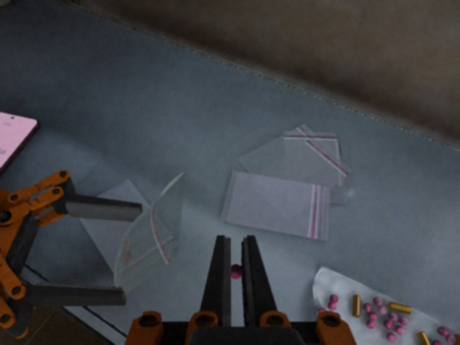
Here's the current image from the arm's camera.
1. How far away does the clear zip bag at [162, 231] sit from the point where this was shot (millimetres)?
224
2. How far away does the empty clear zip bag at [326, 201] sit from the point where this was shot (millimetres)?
391
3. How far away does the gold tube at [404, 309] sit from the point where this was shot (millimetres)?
319
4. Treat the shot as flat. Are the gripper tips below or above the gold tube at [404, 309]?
above
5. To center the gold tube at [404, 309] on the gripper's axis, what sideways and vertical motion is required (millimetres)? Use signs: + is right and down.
[+155, +114]
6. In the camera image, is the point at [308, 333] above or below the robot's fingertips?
below
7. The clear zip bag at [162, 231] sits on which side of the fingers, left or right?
left
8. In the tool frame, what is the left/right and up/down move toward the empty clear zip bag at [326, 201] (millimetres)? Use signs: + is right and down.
[+104, +47]
